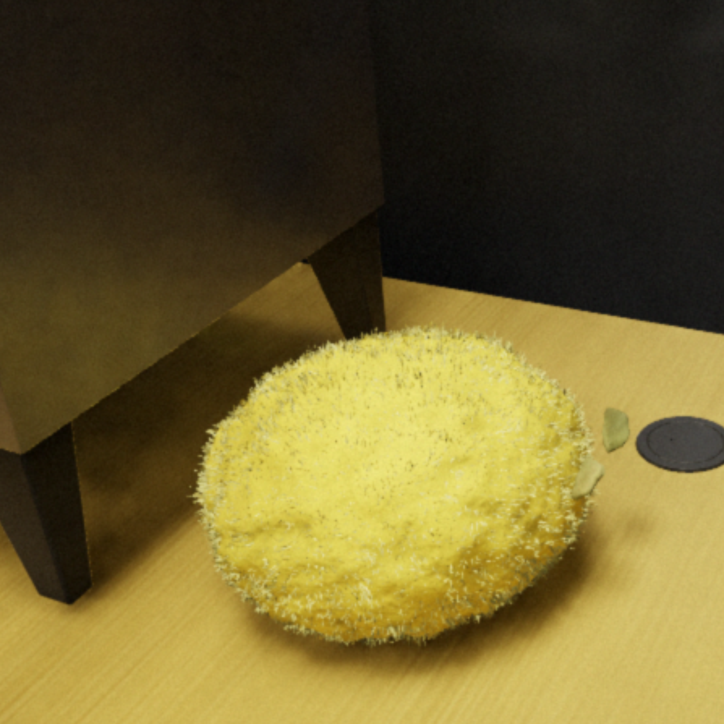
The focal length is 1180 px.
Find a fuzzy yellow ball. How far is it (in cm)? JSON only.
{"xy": [373, 442], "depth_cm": 45.3}
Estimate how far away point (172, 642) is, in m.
0.509
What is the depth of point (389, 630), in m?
0.466
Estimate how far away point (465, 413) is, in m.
0.465
